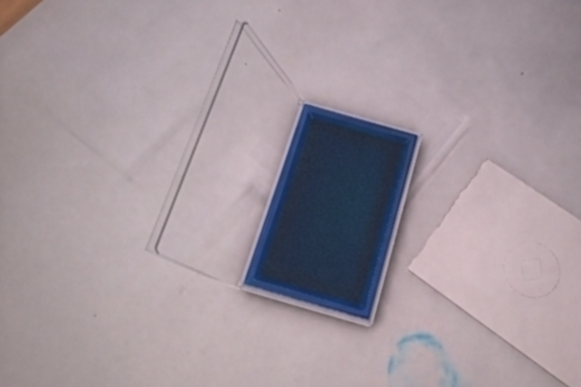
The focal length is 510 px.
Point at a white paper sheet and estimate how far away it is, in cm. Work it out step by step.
Position in the image: (576, 300)
Opposite edges: (499, 336), (578, 218)
Apparent span = sqrt((578 - 499)^2 + (336 - 218)^2) = 142 px
Actual span ≈ 10.2 cm
Depth = focal length * actual span / apparent span = 510 * 10.2 / 142 = 36.6 cm
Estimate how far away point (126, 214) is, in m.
0.350
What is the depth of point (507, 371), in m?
0.335
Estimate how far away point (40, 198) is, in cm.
35.0
